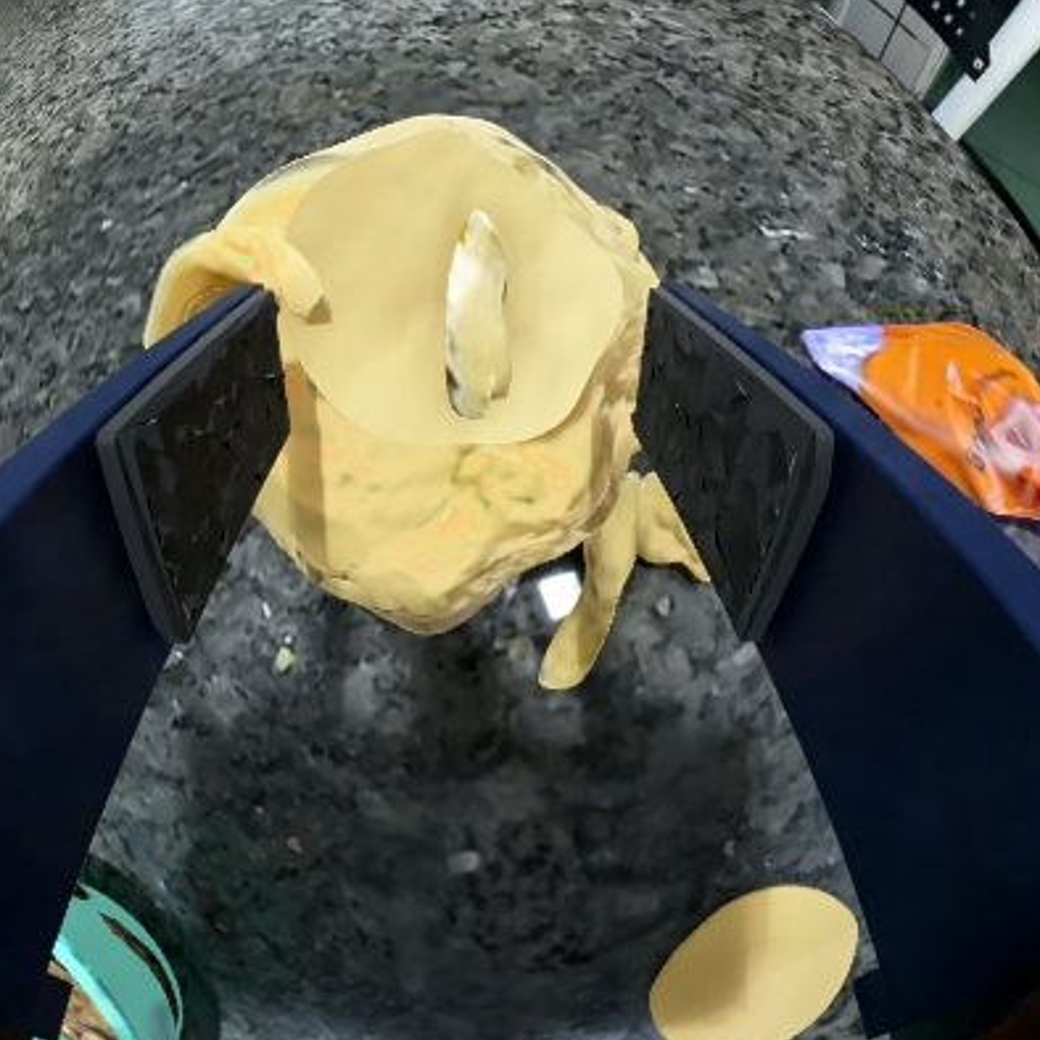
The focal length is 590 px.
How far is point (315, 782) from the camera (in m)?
0.167
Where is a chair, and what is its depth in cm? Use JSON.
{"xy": [954, 109], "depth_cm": 26.6}
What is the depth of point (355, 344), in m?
0.126
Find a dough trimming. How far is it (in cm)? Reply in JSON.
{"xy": [600, 584], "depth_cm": 16.0}
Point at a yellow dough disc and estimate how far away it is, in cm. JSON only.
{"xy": [764, 988], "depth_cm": 12.1}
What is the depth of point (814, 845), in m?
0.137
